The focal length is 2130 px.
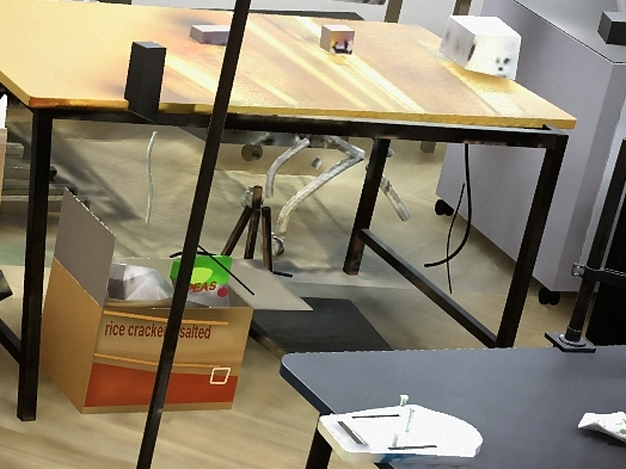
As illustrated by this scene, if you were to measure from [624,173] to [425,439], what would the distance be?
0.78m

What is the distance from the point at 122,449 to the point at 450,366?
128.6cm

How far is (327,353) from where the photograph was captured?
3863mm

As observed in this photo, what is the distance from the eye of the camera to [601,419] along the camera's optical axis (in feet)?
12.29

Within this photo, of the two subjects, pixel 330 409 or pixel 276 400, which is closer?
pixel 330 409

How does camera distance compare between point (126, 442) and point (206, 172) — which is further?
point (126, 442)

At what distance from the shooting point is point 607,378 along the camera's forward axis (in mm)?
4048

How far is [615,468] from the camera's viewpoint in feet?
12.02

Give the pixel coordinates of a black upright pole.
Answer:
[617, 178]

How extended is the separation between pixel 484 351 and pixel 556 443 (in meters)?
0.38

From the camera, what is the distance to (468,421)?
3.71 meters

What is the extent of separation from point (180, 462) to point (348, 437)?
5.065ft

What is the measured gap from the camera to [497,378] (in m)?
3.93

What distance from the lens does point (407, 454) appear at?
3491mm

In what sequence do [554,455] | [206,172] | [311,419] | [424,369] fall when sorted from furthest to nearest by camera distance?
1. [311,419]
2. [424,369]
3. [554,455]
4. [206,172]

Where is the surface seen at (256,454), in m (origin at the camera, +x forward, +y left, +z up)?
(5.112, 0.136, -0.528)

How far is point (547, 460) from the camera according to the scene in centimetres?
363.5

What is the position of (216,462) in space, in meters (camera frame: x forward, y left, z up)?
(5.024, 0.227, -0.539)
